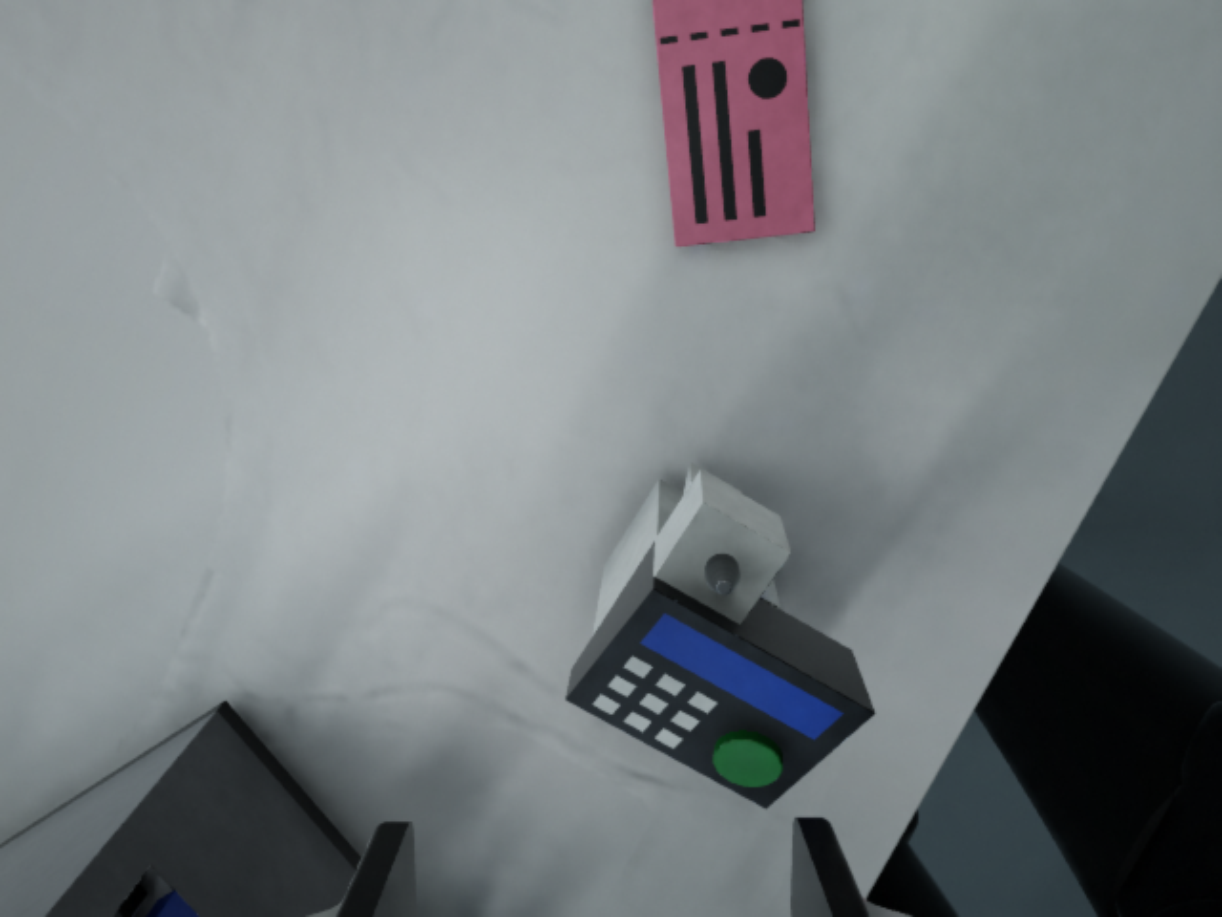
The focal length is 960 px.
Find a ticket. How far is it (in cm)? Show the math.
Location: (758, 144)
Endpoints: (664, 123), (809, 115)
Size in the image = √((809 − 664)² + (123 − 115)²) = 145 px
Real size ≈ 3.4 cm
Depth = focal length × real size / size in the image = 960 × 3.4 / 145 = 22.5 cm
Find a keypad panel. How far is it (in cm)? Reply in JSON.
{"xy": [768, 696], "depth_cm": 20.1}
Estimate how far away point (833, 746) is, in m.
0.204
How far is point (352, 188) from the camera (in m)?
0.241
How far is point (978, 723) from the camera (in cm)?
110.8
